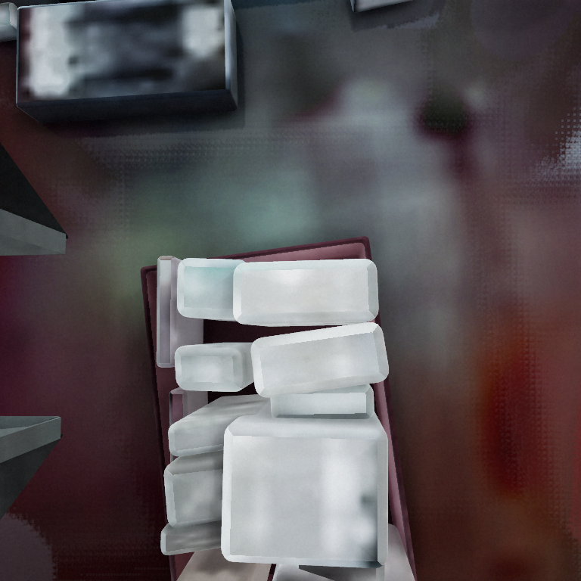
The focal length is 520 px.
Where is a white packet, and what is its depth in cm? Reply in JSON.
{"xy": [302, 513], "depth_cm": 16.0}
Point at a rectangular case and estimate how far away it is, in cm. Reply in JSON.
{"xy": [99, 36], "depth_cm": 24.7}
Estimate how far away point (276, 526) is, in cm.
16.0
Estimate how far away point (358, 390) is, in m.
0.175
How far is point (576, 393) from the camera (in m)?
0.238
